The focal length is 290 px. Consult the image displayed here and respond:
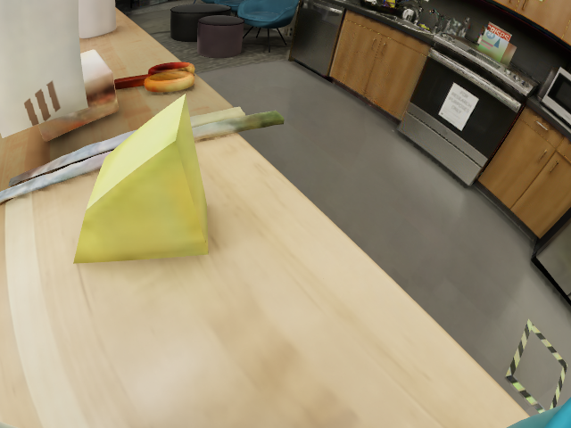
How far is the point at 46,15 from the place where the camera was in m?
0.100

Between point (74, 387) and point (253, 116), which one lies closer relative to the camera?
point (74, 387)

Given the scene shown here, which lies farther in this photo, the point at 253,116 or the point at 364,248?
the point at 364,248

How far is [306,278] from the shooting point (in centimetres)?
15.3

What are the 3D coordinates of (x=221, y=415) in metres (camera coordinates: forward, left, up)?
(0.101, 0.028, -0.086)

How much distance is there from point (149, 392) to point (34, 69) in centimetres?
19.7

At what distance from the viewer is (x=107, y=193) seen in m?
0.105

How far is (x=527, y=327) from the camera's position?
1.157 metres

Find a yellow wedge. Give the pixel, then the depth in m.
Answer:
(160, 163), 0.101 m

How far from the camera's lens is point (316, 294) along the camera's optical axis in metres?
0.147

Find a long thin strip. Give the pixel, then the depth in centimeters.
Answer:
(45, 182), 16.2 centimeters

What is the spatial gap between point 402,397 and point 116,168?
0.171m

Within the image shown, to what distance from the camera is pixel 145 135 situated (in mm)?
113

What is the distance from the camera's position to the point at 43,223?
0.146m

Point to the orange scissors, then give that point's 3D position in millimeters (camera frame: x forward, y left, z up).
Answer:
(162, 83), at (260, 128, 134)

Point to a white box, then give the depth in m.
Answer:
[34, 61], 0.114 m

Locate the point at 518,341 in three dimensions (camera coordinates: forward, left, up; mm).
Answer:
(1102, -1262, -706)

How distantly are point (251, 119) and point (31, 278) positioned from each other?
20.6cm

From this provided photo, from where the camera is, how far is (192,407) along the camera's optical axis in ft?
0.331

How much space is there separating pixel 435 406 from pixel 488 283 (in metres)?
1.671

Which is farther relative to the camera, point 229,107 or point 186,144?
point 229,107
